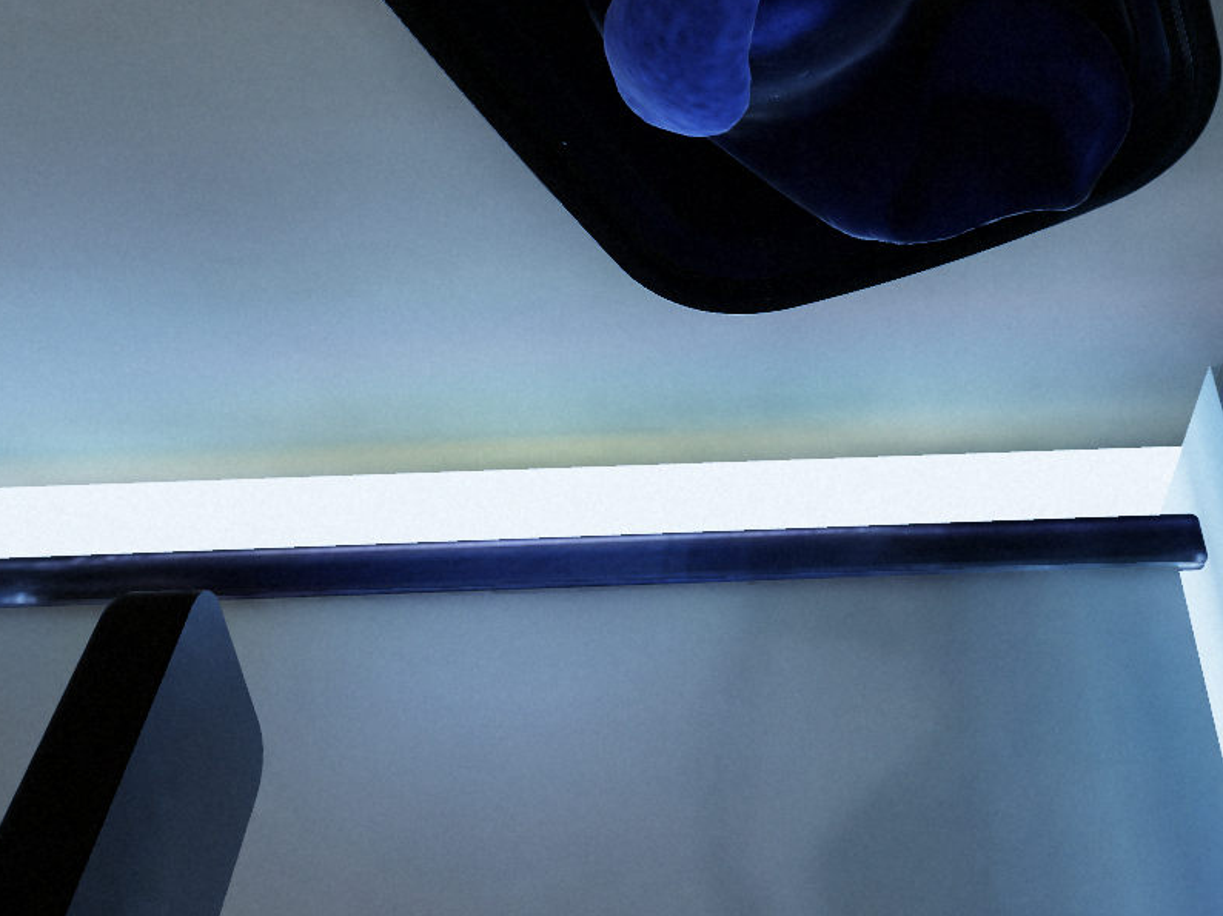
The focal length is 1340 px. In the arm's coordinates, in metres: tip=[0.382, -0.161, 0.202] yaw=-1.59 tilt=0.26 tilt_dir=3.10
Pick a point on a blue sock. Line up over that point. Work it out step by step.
Blue sock: at (692, 17)
Spot straight below the gripper: above the image
Offset right in the image ≈ -0.012 m
Offset up in the image ≈ -0.028 m
Image right, in the arm's axes = (cos(yaw), sin(yaw)) = (cos(-1.59), sin(-1.59)) = (-0.019, -1.000)
Image up, in the arm's axes = (-sin(yaw), cos(yaw)) = (1.000, -0.019)
Move = offset right × image right + offset up × image up = -0.012 × (-0.019, -1.000) + (-0.028) × (1.000, -0.019) = (-0.028, 0.013) m
New position = tip + move = (0.382, -0.161) + (-0.028, 0.013) = (0.354, -0.148) m
Distance to move = √((-0.028)² + 0.013²) = 0.031 m
Lined up to begin with (within 0.02 m)? 0.031 ≥ 0.02, so no
